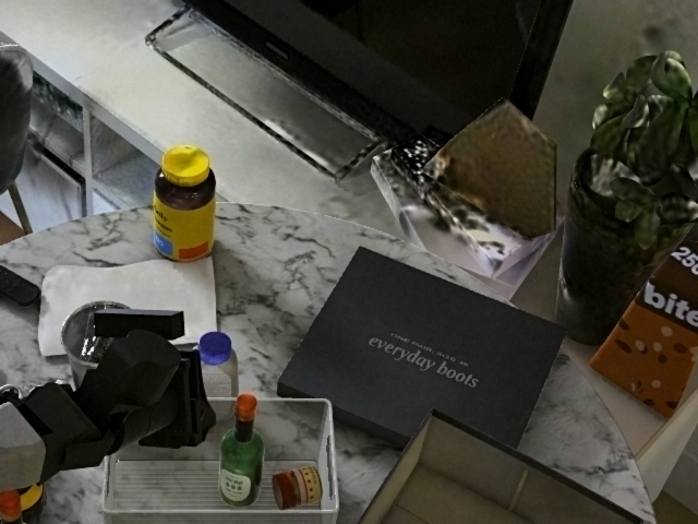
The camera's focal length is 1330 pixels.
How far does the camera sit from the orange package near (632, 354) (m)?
Around 1.87m.
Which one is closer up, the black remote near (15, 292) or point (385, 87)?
The black remote near (15, 292).
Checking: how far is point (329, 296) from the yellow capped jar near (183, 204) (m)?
Around 0.23m.
